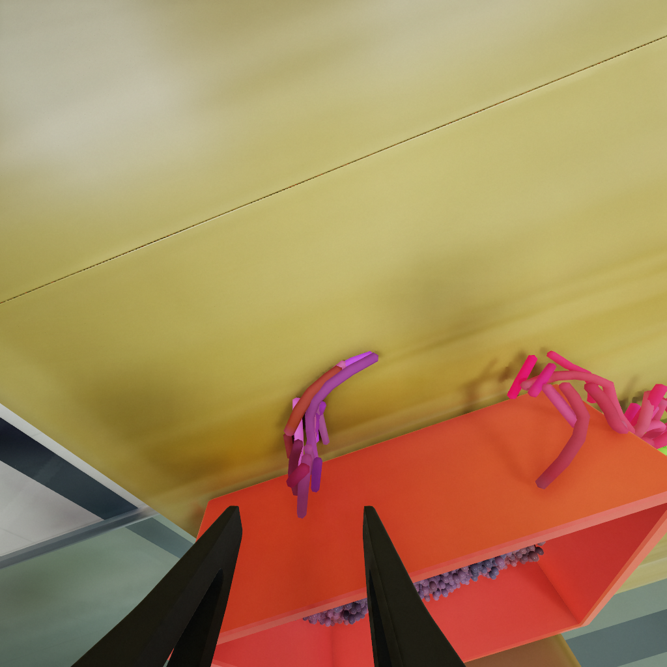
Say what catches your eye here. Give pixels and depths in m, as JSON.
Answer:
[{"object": "purple strands", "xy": [334, 376], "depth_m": 0.114}]

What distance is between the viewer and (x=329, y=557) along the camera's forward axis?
11.2 centimetres

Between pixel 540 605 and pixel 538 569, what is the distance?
26mm

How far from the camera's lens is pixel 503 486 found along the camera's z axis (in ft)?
0.374

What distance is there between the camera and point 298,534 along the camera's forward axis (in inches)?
4.87

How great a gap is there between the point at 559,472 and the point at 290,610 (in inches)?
4.95

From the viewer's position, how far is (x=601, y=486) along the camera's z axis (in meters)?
0.103

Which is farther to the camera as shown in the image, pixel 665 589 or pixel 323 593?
pixel 665 589

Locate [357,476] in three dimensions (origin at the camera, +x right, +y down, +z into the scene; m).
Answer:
(0.014, 0.080, 0.139)

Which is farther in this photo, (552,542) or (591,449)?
(552,542)

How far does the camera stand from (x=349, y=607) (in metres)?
0.181

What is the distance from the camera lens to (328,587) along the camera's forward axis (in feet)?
0.340

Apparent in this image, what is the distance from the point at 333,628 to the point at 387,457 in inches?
9.65

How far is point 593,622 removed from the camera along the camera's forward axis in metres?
0.604

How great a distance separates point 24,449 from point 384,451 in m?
1.606

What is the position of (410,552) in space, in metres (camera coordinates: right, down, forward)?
(0.033, 0.093, 0.105)

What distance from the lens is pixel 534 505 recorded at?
105 mm

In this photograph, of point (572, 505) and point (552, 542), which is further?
point (552, 542)
